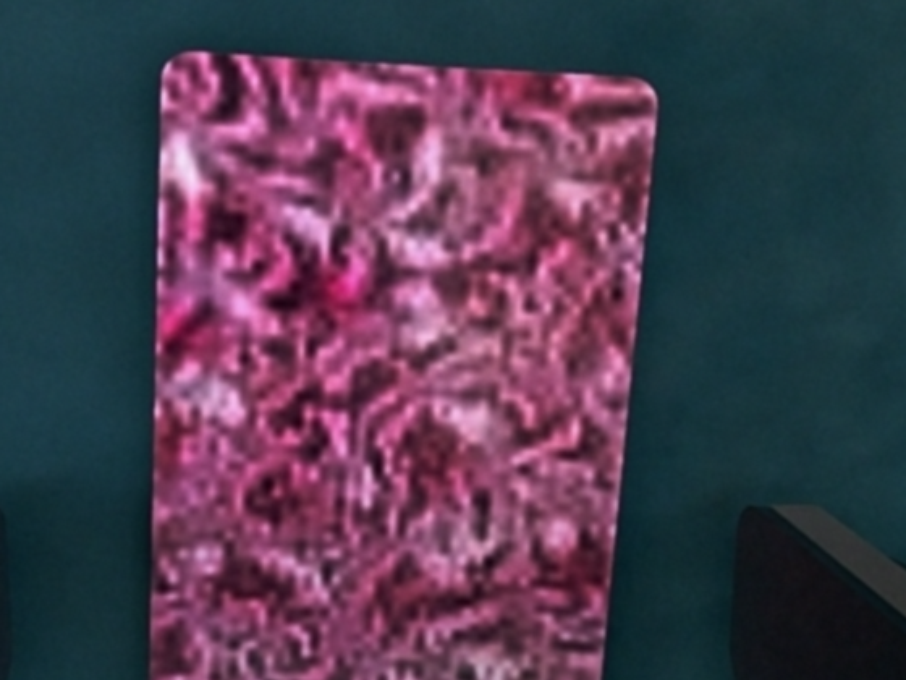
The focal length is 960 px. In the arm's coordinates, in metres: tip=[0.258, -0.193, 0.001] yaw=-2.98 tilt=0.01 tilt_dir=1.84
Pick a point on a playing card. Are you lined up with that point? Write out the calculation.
Playing card: pixel (347, 439)
Where the gripper would land: (368, 547)
Error right in the image: about -0.003 m
Error up in the image: about 0.014 m
Image right, in the arm's axes = (cos(yaw), sin(yaw)) = (cos(-2.98), sin(-2.98)) = (-0.987, -0.161)
Image up, in the arm's axes = (-sin(yaw), cos(yaw)) = (0.161, -0.987)
Move = error right * image right + error up * image up = -0.003 * (-0.987, -0.161) + 0.014 * (0.161, -0.987) = (0.005, -0.013) m
Goal = tip + move = (0.258, -0.193) + (0.005, -0.013) = (0.263, -0.206) m
Distance to move = sqrt(0.005^2 + (-0.013)^2) = 0.014 m
Lined up (within 0.02 m)? 0.014 < 0.02, so yes
